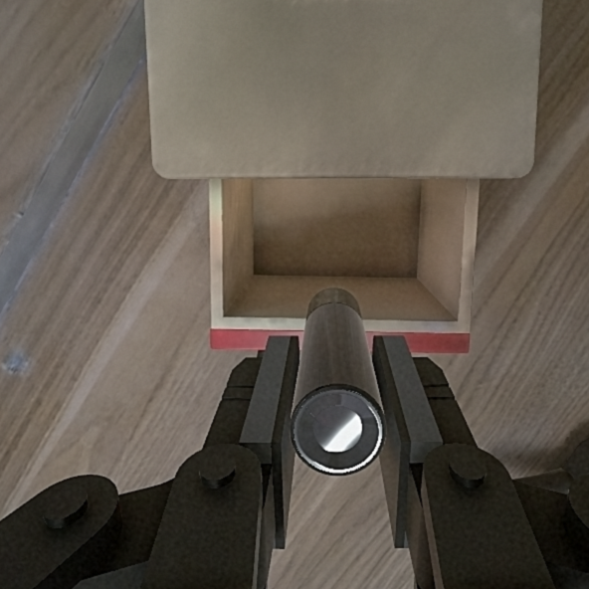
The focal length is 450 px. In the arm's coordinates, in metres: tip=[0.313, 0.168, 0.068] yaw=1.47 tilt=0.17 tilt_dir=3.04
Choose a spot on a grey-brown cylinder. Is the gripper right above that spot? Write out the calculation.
Grey-brown cylinder: at (326, 294)
Going straight down, the gripper lands at: (331, 314)
Offset right in the image ≈ -0.002 m
Offset up in the image ≈ 0.010 m
Image right, in the arm's axes = (cos(yaw), sin(yaw)) = (cos(1.47), sin(1.47)) = (0.101, 0.995)
Image up, in the arm's axes = (-sin(yaw), cos(yaw)) = (-0.995, 0.101)
Move = offset right * image right + offset up * image up = -0.002 * (0.101, 0.995) + 0.010 * (-0.995, 0.101) = (-0.010, -0.001) m
Goal = tip + move = (0.313, 0.168) + (-0.010, -0.001) = (0.303, 0.167) m
Length of the move = sqrt((-0.010)^2 + (-0.001)^2) = 0.010 m
Lined up (within 0.02 m)? 0.010 < 0.02, so yes
